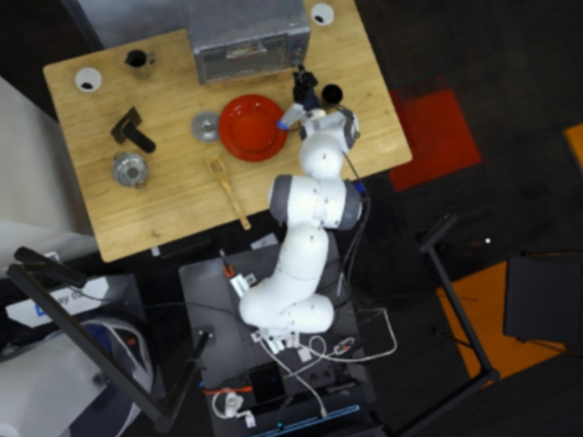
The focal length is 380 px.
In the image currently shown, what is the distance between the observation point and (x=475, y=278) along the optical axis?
2381 mm

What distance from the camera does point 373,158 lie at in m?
1.499

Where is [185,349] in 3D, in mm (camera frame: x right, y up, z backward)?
(-586, -725, -2075)

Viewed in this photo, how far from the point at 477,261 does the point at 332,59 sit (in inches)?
61.49

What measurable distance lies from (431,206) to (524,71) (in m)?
1.104

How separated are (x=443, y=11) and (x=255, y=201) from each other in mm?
2026

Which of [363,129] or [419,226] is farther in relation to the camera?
[419,226]

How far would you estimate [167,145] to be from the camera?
136.1cm

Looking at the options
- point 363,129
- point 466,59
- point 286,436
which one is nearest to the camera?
point 286,436

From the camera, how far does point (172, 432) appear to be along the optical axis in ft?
6.643

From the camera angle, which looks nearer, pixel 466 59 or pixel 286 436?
pixel 286 436

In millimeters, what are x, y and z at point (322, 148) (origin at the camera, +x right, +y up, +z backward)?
(69, 160, -890)

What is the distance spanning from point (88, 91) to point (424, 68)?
199.6cm

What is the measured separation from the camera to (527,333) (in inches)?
74.40

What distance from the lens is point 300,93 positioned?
52.72 inches

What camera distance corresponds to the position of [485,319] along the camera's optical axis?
7.752ft

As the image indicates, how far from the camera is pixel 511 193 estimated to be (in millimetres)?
2480
